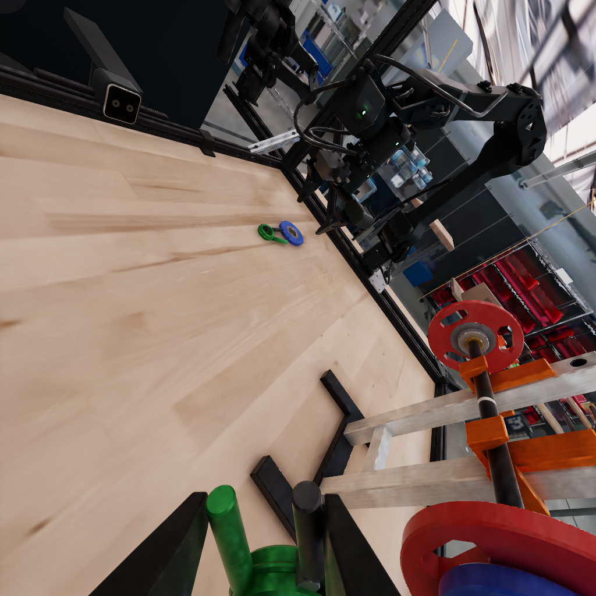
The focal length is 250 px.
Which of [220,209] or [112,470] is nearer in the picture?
[112,470]

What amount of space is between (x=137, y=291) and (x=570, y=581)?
32.2 cm

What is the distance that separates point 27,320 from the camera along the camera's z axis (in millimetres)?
187

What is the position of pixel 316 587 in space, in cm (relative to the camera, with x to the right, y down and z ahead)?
(0.6, 8.7, 7.5)

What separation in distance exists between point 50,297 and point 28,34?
4.933 ft

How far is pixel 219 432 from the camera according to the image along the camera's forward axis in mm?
238

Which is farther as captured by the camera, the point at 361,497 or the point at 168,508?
the point at 361,497

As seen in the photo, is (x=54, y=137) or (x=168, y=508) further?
(x=54, y=137)

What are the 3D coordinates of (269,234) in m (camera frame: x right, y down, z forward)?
(-0.055, -0.122, 0.482)

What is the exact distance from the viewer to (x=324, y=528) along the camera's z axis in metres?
0.066

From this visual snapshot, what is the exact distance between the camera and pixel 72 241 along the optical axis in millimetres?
238

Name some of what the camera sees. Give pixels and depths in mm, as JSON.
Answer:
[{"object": "hook", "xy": [516, 373], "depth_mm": 220}, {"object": "red plate", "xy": [440, 339], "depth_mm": 321}, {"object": "blue plate", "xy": [298, 237], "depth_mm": 546}]

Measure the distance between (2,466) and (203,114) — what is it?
188.0cm

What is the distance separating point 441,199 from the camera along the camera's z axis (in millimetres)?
546

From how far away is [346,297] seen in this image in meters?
0.571

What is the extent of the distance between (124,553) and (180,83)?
71.74 inches

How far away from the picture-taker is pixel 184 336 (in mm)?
264

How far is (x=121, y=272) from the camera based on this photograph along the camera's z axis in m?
0.254
